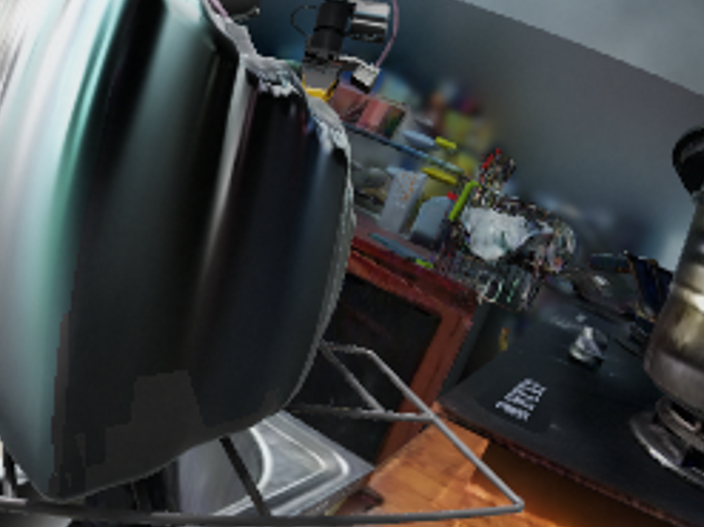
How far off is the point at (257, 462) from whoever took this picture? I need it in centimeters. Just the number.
40.7

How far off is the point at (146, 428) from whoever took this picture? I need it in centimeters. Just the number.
10.0

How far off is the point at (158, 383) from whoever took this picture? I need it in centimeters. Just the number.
10.2

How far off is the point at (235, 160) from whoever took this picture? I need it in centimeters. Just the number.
11.6

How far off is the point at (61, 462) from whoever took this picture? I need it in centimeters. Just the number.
8.4

